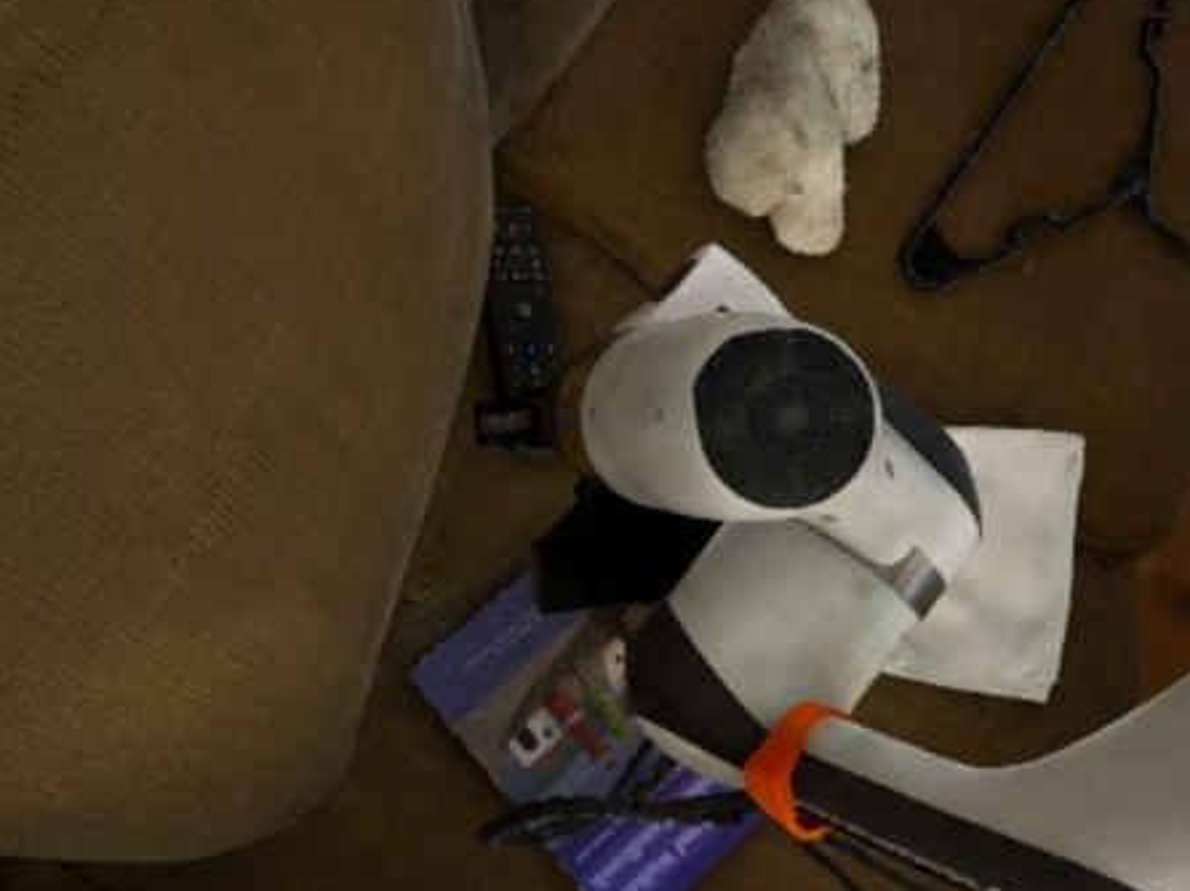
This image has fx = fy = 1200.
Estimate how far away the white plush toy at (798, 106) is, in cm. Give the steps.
Actual span ≈ 11.0 cm
Opposite edges: (728, 85), (872, 130)
Span in pixels = sqrt((872 - 728)^2 + (130 - 85)^2) = 151 px
Depth = focal length * actual span / span in pixels = 1200 * 11.0 / 151 = 87.4 cm
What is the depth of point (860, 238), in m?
0.87
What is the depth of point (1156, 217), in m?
0.93
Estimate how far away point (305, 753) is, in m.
0.57
